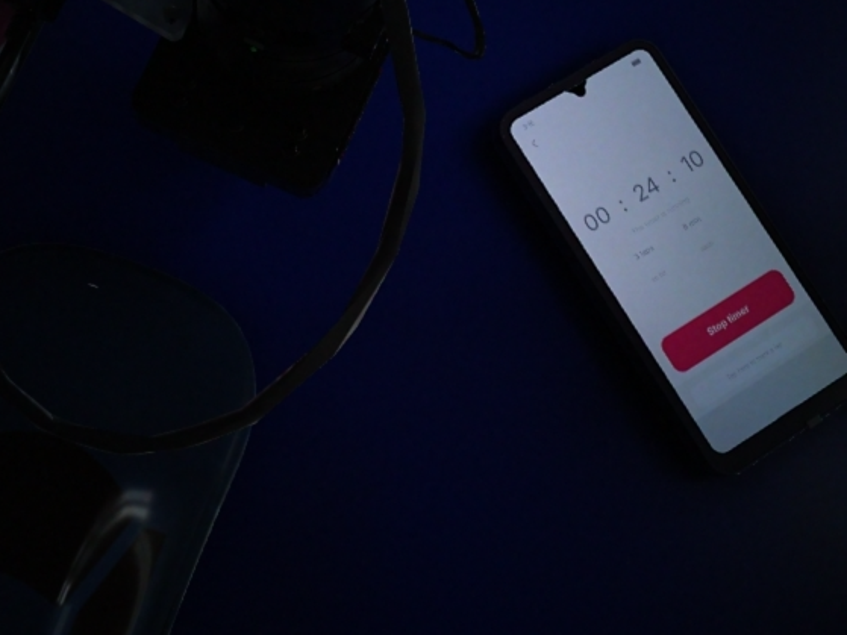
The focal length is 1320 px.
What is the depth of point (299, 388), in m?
0.508
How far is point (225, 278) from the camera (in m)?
0.513
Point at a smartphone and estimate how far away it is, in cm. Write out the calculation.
Location: (609, 137)
Edges: (566, 77), (795, 436)
Span in the image = sqrt((795 - 566)^2 + (436 - 77)^2) = 426 px
Actual span ≈ 16.7 cm
Depth = focal length * actual span / span in the image = 1320 * 16.7 / 426 = 51.7 cm
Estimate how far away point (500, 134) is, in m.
0.522
